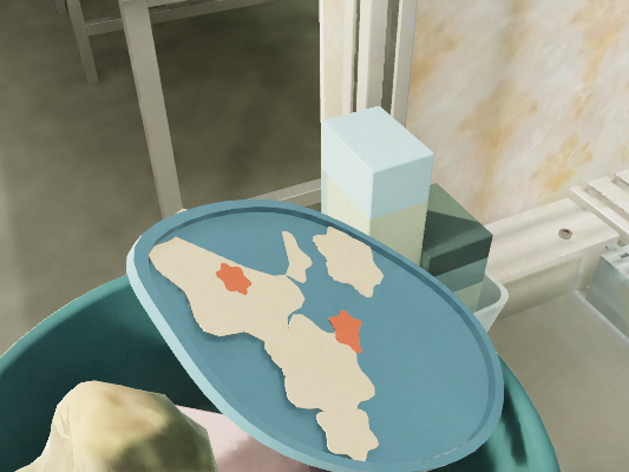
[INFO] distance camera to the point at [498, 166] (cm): 50.0
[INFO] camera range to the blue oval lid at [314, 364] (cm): 23.2
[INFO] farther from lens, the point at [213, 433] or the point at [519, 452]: point at [213, 433]
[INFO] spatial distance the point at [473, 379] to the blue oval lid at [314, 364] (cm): 8.1
